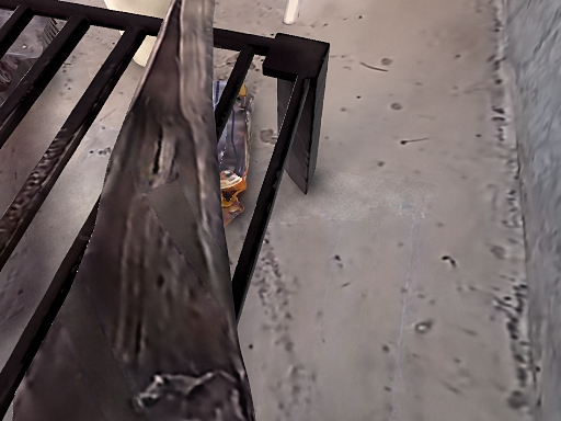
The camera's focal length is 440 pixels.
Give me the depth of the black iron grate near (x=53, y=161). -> 264 mm.
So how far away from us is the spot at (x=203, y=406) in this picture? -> 168 mm.
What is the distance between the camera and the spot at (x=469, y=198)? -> 428 mm.
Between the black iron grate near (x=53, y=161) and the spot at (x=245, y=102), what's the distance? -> 255 mm.
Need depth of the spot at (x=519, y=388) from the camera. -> 342 mm.
